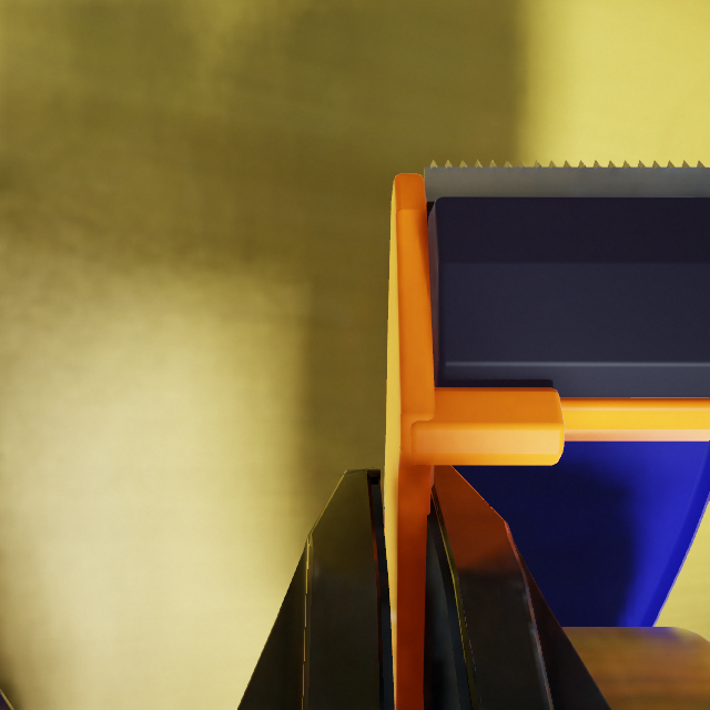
the point at (457, 411) depth estimate (millimetres): 93
the point at (541, 303) compared to the point at (547, 556), nearer: point at (541, 303)
the point at (547, 556) / the point at (665, 320) distance (millimetres): 73
range to the point at (614, 469) (millimetres): 142
the point at (665, 320) distance to camera (millimetres): 95
the point at (402, 515) depth from viewpoint (millimetres): 99
the point at (541, 303) to the point at (457, 411) straight line (millimetres): 16
the point at (275, 627) distance to camera (millimetres): 87
